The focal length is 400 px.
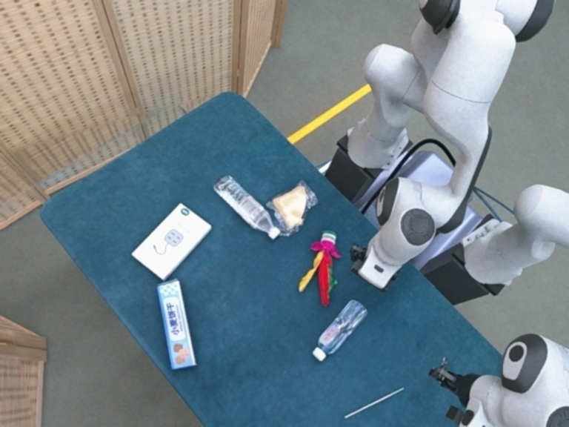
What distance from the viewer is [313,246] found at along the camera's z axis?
115.3 cm

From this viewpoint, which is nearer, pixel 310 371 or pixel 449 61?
pixel 449 61

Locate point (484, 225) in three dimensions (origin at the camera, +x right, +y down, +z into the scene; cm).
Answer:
(63.1, 3.8, 126.6)

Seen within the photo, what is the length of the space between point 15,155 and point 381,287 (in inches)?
57.64

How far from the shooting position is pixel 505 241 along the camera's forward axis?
41.69 inches

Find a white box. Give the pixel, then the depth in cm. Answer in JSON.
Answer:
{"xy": [174, 239], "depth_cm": 110.3}

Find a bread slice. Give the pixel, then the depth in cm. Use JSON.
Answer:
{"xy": [297, 196], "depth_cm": 120.9}

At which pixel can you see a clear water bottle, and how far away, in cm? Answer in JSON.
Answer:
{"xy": [250, 207], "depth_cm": 112.9}

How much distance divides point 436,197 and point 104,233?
0.859 metres

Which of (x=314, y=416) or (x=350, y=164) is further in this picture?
(x=350, y=164)

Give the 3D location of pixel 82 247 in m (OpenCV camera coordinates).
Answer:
(-0.544, 0.093, 1.083)

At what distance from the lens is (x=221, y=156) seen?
4.088 ft

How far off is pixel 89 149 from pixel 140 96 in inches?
13.19

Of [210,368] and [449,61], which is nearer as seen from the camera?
[449,61]

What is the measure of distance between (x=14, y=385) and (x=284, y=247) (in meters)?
1.050

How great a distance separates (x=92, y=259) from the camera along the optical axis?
107.5cm

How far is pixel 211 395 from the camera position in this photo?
0.993 meters

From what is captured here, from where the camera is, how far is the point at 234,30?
166.9cm

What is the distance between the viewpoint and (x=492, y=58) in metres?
0.627

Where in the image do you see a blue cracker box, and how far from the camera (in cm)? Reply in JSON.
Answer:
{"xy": [185, 351], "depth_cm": 97.6}

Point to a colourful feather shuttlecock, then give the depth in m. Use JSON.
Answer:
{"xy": [326, 273], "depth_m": 1.131}

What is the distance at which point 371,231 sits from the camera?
1.223m
